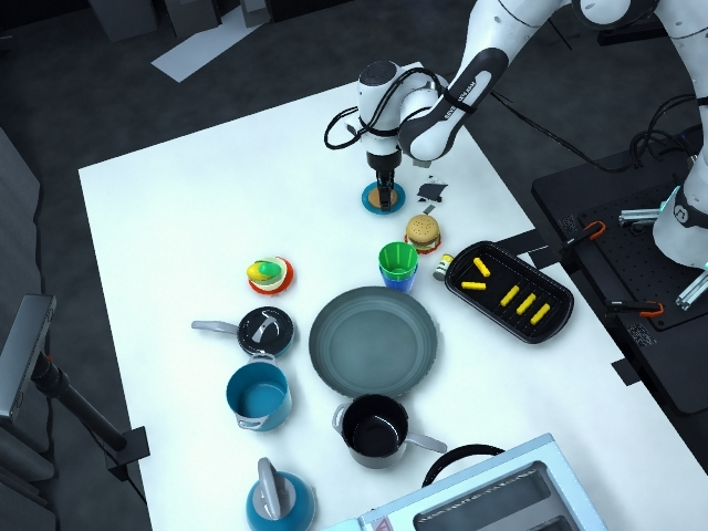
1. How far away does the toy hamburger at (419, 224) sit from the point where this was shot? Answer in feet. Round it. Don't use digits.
Five feet.
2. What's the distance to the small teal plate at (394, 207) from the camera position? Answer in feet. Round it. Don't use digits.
Five feet.
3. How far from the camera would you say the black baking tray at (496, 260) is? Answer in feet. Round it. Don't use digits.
Five feet.
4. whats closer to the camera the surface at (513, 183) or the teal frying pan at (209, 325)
The teal frying pan at (209, 325).
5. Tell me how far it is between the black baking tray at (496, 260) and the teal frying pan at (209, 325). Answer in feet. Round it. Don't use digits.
Two feet.
